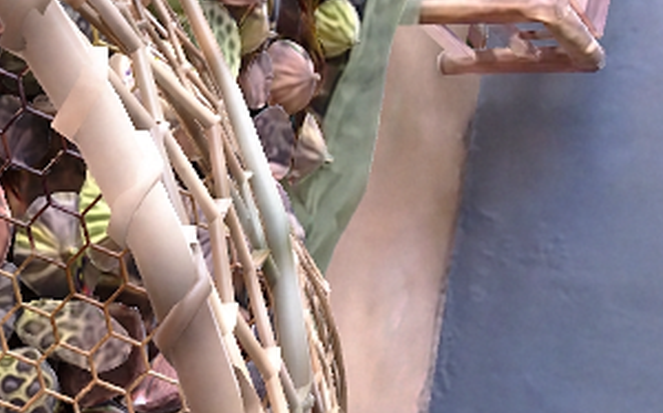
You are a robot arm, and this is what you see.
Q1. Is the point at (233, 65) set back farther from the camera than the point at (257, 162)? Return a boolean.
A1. True

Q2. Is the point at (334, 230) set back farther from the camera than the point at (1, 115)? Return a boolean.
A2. True

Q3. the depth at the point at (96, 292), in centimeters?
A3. 92.8

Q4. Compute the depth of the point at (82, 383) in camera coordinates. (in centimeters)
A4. 89.0

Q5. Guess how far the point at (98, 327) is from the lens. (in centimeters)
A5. 87.0

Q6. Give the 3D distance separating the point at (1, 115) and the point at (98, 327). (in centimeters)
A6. 22.7

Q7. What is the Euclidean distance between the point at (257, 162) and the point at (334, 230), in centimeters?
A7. 122.6

